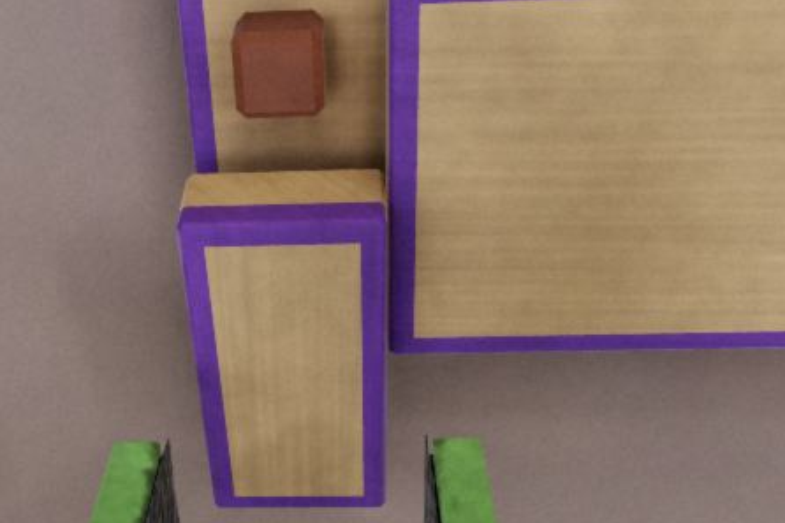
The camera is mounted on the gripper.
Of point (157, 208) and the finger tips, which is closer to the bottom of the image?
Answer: the finger tips
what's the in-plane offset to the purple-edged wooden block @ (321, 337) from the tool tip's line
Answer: 0.3 centimetres to the right and 1.4 centimetres up
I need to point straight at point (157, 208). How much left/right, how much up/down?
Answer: 2.9 centimetres to the left and 1.7 centimetres up
